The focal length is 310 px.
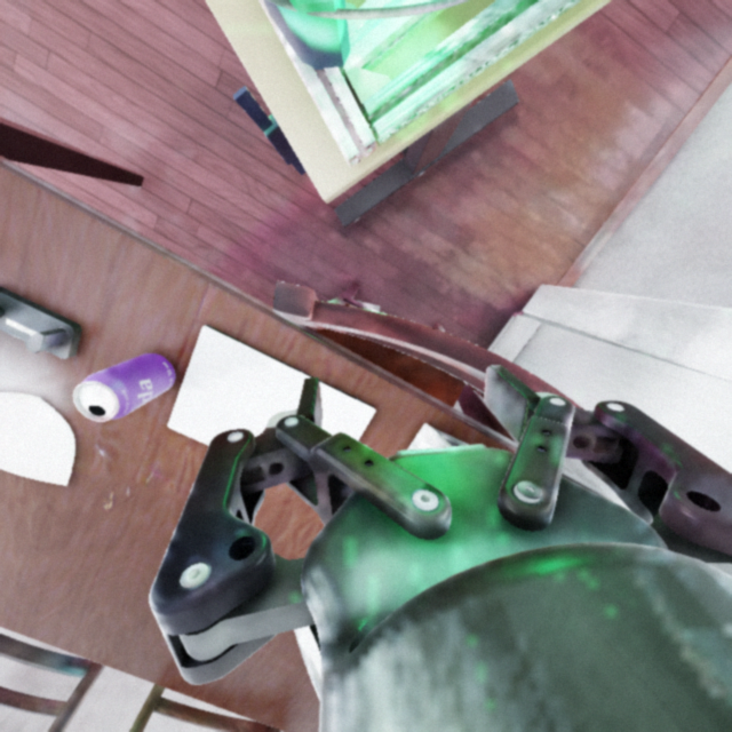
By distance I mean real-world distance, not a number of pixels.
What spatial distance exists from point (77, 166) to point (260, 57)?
856mm

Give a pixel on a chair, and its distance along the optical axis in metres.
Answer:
(8, 646), 0.985 metres

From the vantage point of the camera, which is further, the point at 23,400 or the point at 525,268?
the point at 525,268

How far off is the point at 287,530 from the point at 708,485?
2.112 ft

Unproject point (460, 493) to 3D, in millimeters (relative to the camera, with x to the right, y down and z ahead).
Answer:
(25, 34, 82)

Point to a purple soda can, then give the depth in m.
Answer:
(109,398), 0.394 m

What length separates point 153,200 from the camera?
3.695ft

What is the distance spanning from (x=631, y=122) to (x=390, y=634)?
5.005ft

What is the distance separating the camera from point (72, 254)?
0.456m

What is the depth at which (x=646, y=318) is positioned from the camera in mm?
685

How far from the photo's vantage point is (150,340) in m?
0.493

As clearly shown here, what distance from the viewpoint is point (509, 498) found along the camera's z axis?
74 millimetres

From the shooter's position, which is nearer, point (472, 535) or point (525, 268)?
point (472, 535)

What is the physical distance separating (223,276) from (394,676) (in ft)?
4.406

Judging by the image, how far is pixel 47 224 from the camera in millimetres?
444

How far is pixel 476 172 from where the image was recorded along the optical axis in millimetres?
1064

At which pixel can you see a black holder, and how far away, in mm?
[26,326], 477 mm

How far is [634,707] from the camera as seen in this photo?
0.087 feet

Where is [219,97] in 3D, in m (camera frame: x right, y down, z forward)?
(-0.481, -0.878, 1.023)

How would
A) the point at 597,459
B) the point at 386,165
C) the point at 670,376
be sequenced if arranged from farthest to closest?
the point at 386,165 > the point at 670,376 > the point at 597,459
